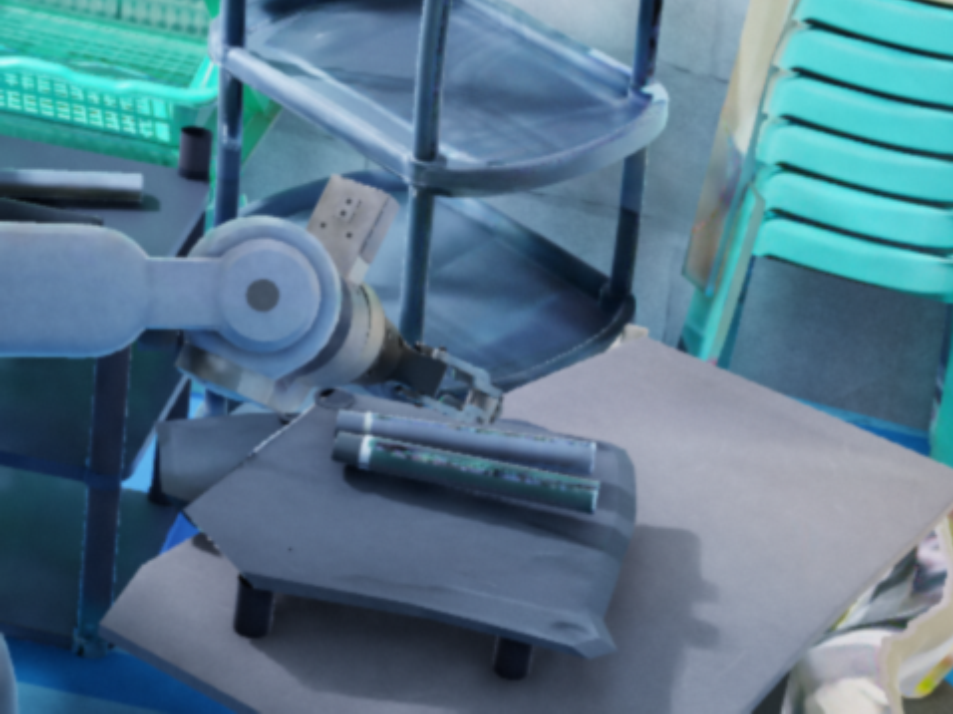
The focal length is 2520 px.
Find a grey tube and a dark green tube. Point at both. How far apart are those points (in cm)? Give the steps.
Grey tube: at (32, 178), depth ≈ 235.2 cm
Dark green tube: at (529, 483), depth ≈ 190.7 cm
Gap in the image plane ≈ 54.0 cm
Depth gap = 235.2 - 190.7 = 44.5 cm
Straight-line distance = √(gap in the image plane² + depth gap²) = √(54.0² + 44.5²) = 70.0 cm
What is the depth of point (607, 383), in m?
2.220
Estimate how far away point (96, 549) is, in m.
2.343
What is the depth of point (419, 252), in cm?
237.7
